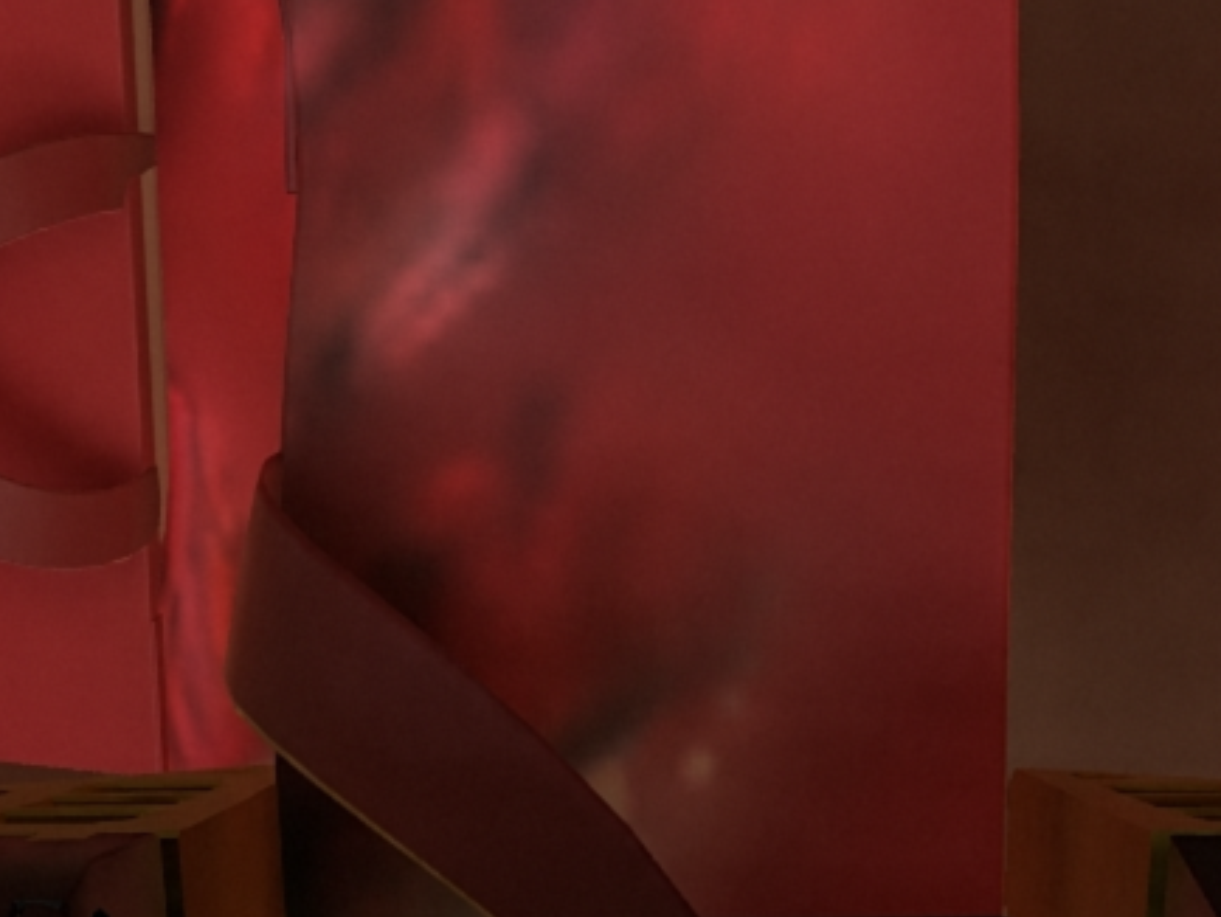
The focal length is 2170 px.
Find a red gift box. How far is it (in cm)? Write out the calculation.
Pixel: (724, 82)
Edges: (290, 294), (1015, 301)
Size in pixels = sqrt((1015 - 290)^2 + (301 - 294)^2) = 725 px
Physical size ≈ 5.4 cm
Depth = focal length * physical size / size in pixels = 2170 * 5.4 / 725 = 16.2 cm
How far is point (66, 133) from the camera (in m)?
0.369
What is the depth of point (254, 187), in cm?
36.5
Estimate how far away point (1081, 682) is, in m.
0.488
